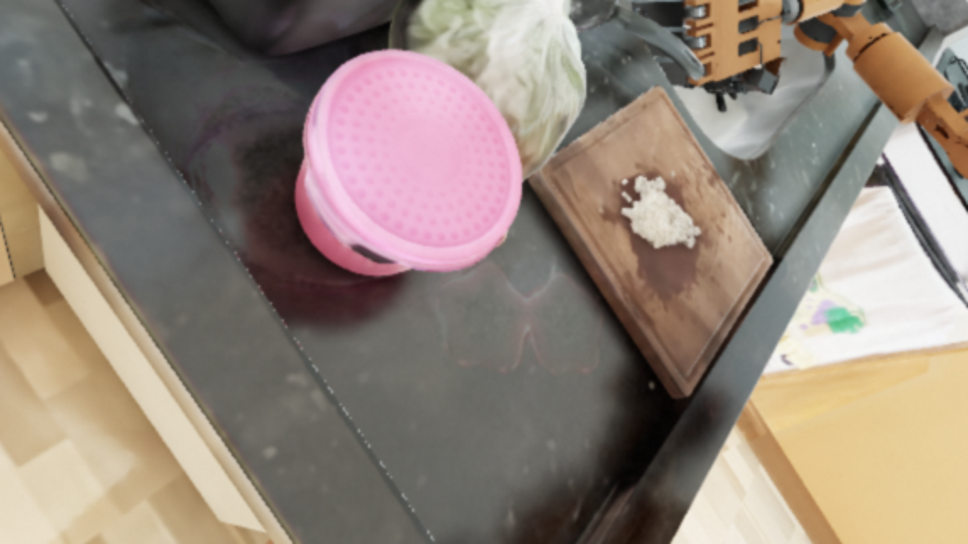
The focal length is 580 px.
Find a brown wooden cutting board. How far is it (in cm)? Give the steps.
Pixel: (578, 183)
Opposite edges: (591, 129), (728, 333)
Size in pixels = sqrt((728 - 591)^2 + (333 - 129)^2) = 246 px
Real size ≈ 23.8 cm
Distance = focal length * real size / size in pixels = 580 * 23.8 / 246 = 56.1 cm
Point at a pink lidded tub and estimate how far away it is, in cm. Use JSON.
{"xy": [362, 250], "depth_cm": 30.3}
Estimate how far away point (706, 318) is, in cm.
55.6
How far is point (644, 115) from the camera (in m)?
0.612
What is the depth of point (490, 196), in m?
0.357
